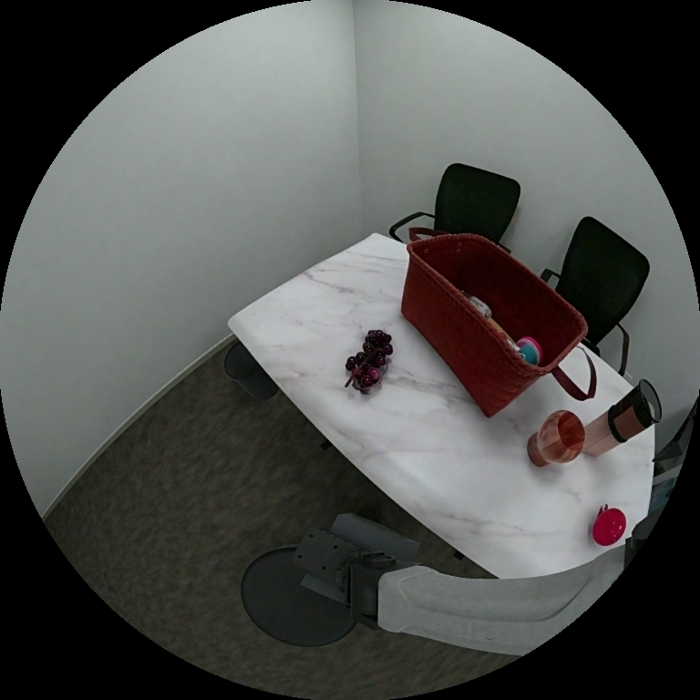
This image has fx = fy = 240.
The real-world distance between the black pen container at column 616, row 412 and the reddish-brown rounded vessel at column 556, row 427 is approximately 0.165 metres.
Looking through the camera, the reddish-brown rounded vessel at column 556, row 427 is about 0.280 metres away.
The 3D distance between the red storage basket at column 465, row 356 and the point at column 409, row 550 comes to 0.344 metres.
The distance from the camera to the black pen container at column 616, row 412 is 0.241 metres.
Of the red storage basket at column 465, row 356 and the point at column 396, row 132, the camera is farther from the point at column 396, row 132.
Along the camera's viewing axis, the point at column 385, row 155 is 1.226 metres out.
